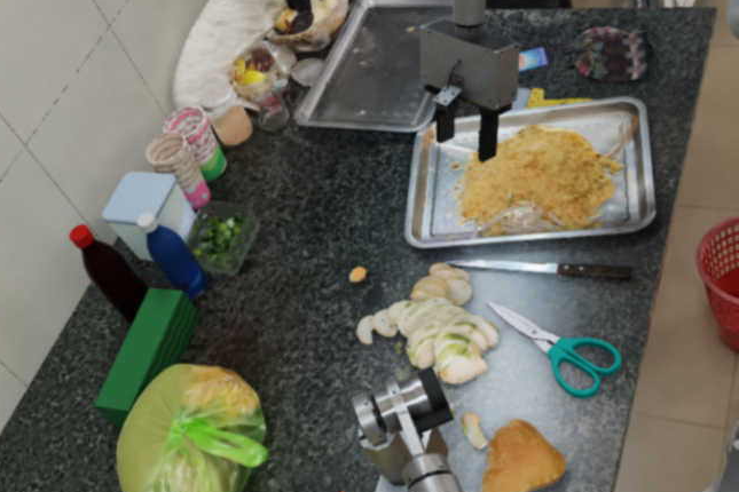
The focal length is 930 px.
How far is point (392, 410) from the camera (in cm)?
95.1
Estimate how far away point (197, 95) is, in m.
1.86
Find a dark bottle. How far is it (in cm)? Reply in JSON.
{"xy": [118, 272], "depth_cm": 152.8}
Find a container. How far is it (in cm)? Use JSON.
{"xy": [142, 196], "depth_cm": 163.9}
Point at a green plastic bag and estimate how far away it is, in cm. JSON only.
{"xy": [203, 422], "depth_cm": 131.1}
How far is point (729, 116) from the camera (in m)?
2.51
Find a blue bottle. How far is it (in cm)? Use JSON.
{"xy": [167, 250], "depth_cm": 153.5}
